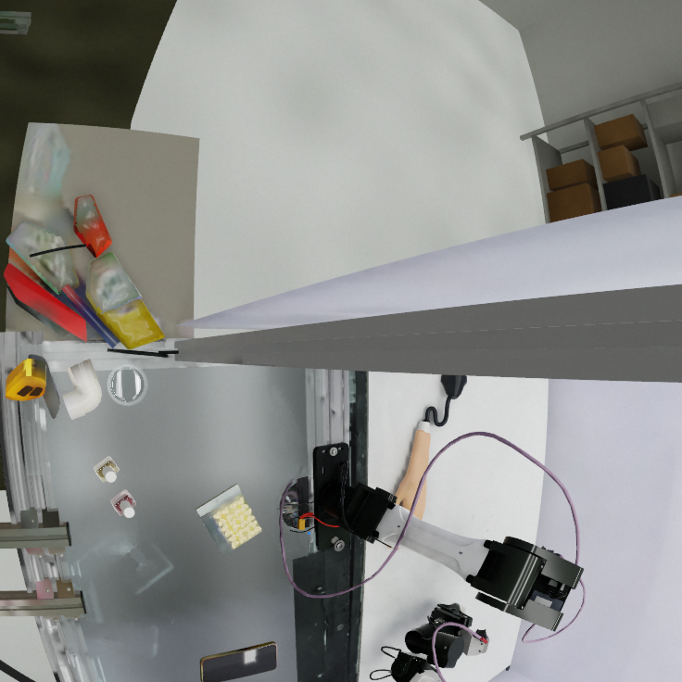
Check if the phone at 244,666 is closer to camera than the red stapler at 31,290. No.
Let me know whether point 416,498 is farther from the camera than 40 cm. Yes.
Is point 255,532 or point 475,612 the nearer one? Point 255,532.
